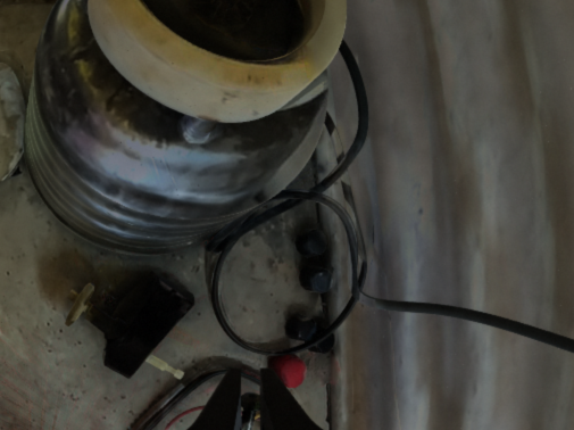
1. From the camera, how far is the black knob seen at (306,247)?
About 13.6 inches.
2. Depth order question: does the black angular box seen at (140,331) come after the dark grey power cord seen at (570,345) going away from the camera?
Yes.
3. Guess how far the point at (287,298) is from the lens.
About 13.8 inches.
4. Figure out whether the point at (10,183) or the point at (300,303) is nearer the camera.
The point at (10,183).
5. The point at (248,307) is less than 7 inches from camera, true?
No.
